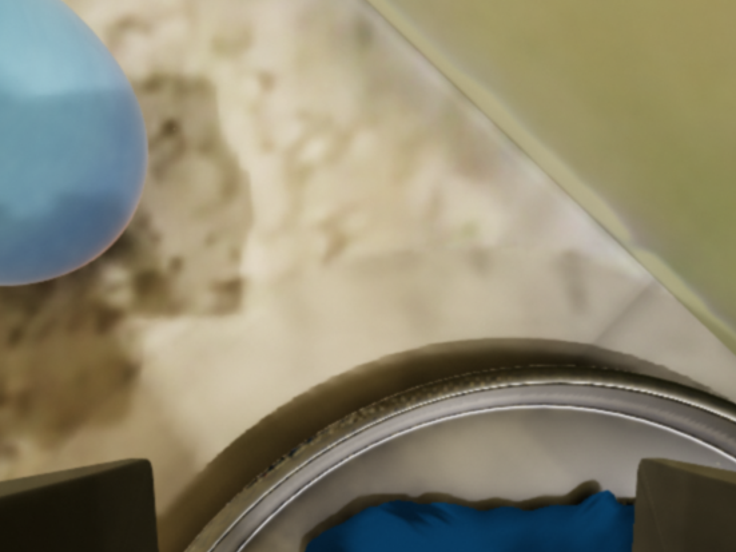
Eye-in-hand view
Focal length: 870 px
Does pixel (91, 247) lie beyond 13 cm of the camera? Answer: Yes
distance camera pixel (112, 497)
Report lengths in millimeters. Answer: Roughly 84 mm
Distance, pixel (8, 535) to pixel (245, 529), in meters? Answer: Roughly 0.205 m
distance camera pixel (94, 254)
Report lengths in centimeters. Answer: Roughly 26.7 cm
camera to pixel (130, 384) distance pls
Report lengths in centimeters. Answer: Roughly 28.2 cm
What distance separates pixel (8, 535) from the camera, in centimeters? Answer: Roughly 6.4 cm
